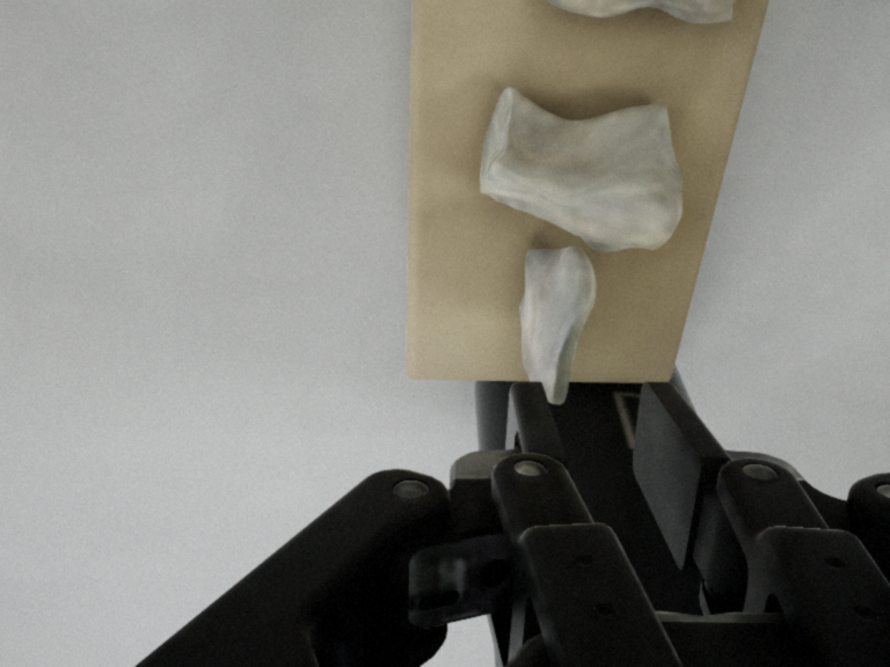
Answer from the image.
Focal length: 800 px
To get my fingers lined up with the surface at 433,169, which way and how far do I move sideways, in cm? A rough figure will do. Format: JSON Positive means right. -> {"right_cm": -3}
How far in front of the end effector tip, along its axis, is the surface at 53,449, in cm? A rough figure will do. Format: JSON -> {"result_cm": 13}
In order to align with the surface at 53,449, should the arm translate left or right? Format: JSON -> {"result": "left"}
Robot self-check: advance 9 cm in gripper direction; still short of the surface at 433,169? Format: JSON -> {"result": false}
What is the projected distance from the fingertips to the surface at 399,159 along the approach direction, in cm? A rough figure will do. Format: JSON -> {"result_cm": 10}
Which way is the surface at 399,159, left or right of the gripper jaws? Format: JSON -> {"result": "left"}
